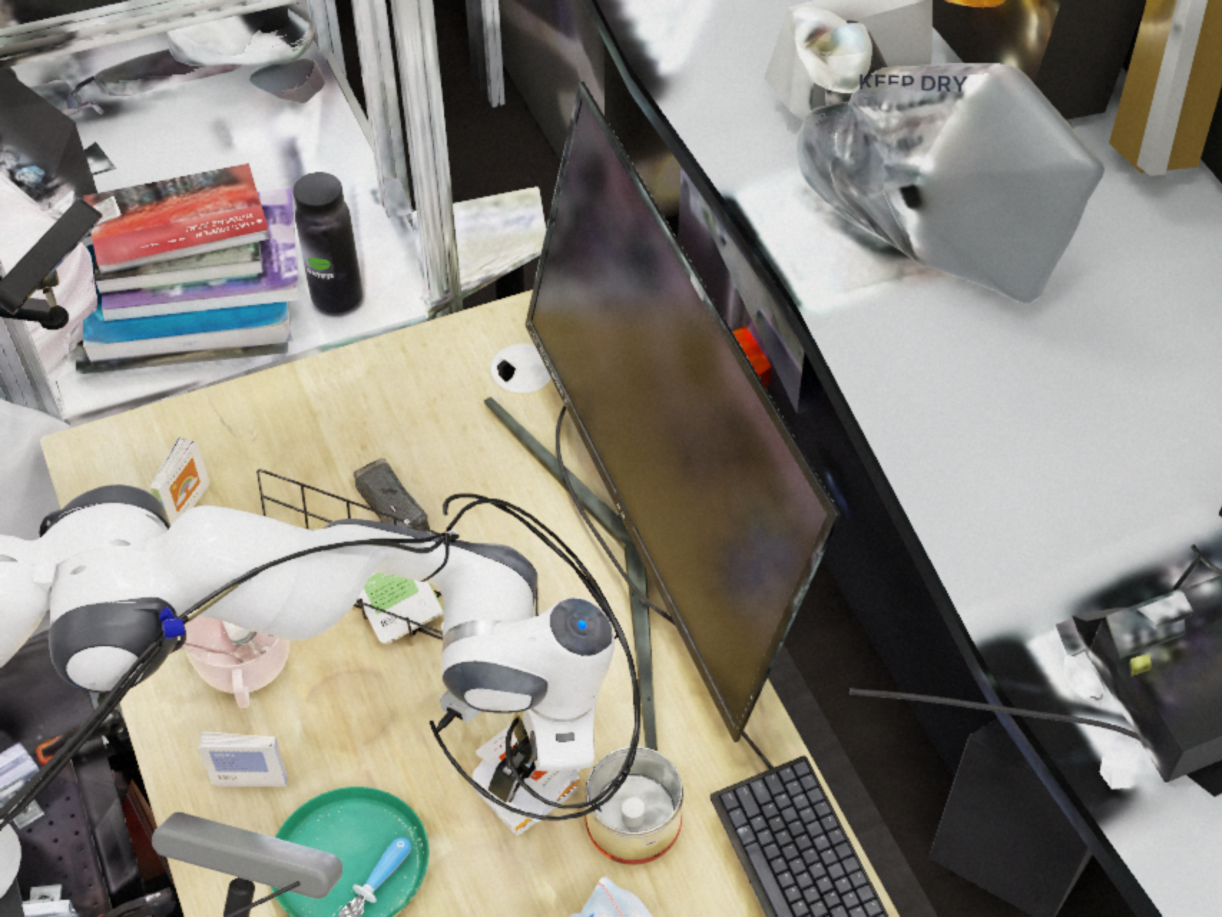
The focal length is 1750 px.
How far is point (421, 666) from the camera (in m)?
2.240
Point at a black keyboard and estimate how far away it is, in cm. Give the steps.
Position in the image: (790, 860)
Endpoints: (748, 881), (845, 832)
Span in pixels = √((845 - 748)² + (881 - 832)²) = 109 px
Physical span ≈ 12.7 cm
Depth = focal length · physical span / span in pixels = 1750 · 12.7 / 109 = 203.9 cm
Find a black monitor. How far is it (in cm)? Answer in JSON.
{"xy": [717, 543], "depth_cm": 207.4}
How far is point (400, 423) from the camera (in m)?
2.478
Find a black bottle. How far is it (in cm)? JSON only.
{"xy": [318, 234], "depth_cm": 252.6}
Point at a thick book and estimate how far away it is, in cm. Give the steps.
Position in the image: (184, 325)
Endpoints: (83, 324), (290, 307)
Span in pixels = √((290 - 83)² + (324 - 307)²) = 208 px
Physical span ≈ 29.5 cm
Depth = focal length · physical span / span in pixels = 1750 · 29.5 / 208 = 248.2 cm
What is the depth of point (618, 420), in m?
2.274
